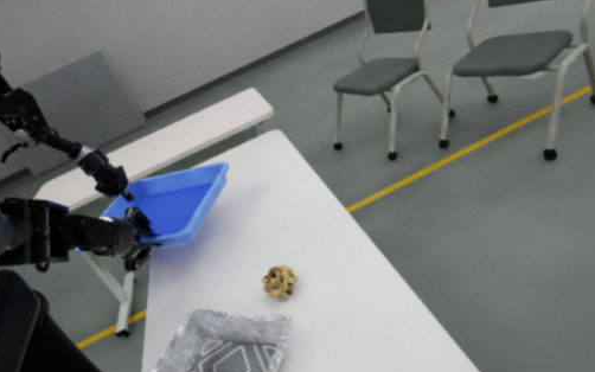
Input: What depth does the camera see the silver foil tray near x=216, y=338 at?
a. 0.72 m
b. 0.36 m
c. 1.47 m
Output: a
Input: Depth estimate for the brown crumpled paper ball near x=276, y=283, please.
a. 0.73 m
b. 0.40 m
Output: a
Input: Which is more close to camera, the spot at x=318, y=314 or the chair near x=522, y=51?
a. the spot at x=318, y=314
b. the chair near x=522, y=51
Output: a
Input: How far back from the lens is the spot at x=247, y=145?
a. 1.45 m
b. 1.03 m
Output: a
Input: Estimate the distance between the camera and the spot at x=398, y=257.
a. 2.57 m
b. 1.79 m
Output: b
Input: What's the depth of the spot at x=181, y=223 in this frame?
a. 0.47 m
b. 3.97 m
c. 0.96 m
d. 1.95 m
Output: c
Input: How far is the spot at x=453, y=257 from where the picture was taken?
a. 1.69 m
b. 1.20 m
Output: a
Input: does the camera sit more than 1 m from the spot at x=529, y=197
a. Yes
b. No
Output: a
